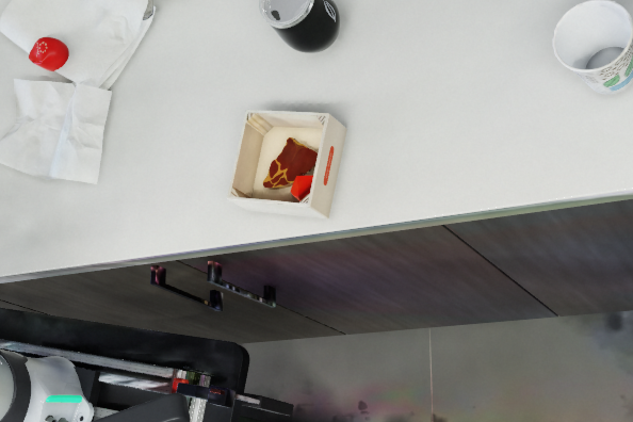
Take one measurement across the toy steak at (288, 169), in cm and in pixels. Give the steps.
Physical span: about 7.5 cm
Opposite edges: (275, 189), (306, 146)
Span in pixels = sqrt((306 - 275)^2 + (189 - 146)^2) = 53 px
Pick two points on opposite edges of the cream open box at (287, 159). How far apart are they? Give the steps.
Physical span: about 14.5 cm
Opposite edges: (276, 214), (297, 111)
Span in pixels = sqrt((297 - 276)^2 + (214 - 111)^2) = 105 px
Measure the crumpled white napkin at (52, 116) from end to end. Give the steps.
Physical span: about 16.1 cm
Opposite edges: (42, 179), (58, 82)
Span in pixels = sqrt((58 - 42)^2 + (179 - 82)^2) = 98 px
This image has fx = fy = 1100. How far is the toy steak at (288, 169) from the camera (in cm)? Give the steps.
Depth = focal length * physical span / span in pixels = 1100 * 7.5 / 53 = 155.7 cm
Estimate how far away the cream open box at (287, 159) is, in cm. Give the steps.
Depth = focal length * physical span / span in pixels = 1100 * 14.5 / 105 = 151.9 cm
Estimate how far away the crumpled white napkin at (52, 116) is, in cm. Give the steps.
Depth = focal length * physical span / span in pixels = 1100 * 16.1 / 98 = 180.7 cm
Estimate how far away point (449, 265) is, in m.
1.731
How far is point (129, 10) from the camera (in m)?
1.767
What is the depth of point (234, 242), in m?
1.590
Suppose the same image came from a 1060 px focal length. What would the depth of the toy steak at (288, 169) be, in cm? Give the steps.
Depth = focal length * physical span / span in pixels = 1060 * 7.5 / 53 = 150.0 cm
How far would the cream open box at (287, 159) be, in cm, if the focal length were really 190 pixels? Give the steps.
Depth = focal length * physical span / span in pixels = 190 * 14.5 / 105 = 26.2 cm
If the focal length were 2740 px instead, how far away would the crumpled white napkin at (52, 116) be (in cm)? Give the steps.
Depth = focal length * physical span / span in pixels = 2740 * 16.1 / 98 = 450.1 cm
